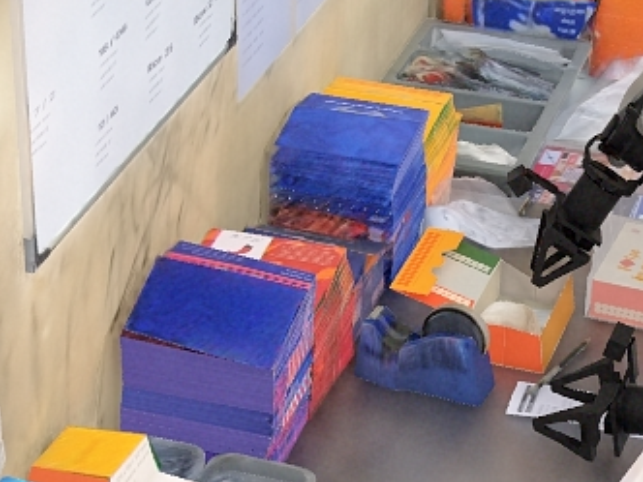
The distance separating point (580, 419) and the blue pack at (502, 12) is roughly 4.1 ft.
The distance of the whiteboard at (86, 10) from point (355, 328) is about 2.4 ft.
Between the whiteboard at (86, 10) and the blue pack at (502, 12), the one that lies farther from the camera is the blue pack.
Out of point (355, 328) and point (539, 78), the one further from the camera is point (539, 78).
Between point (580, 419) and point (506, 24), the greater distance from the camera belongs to point (506, 24).
